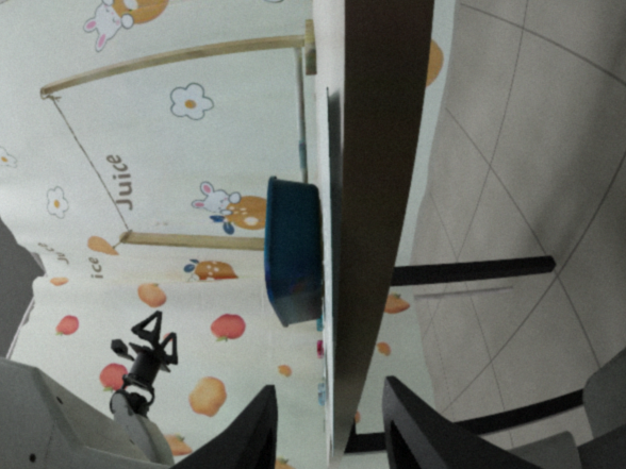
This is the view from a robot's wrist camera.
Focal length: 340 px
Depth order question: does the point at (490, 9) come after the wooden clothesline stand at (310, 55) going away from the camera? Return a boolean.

true

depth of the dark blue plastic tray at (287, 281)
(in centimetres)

37.5 cm

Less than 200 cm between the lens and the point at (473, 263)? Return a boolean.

true

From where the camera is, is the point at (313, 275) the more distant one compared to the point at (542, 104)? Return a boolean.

false

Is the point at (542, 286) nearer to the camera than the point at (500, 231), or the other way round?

the point at (542, 286)

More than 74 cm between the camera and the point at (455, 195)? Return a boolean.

true

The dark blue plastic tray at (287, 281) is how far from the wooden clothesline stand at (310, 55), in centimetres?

25.1 cm

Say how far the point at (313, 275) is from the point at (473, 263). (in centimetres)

70.3 cm

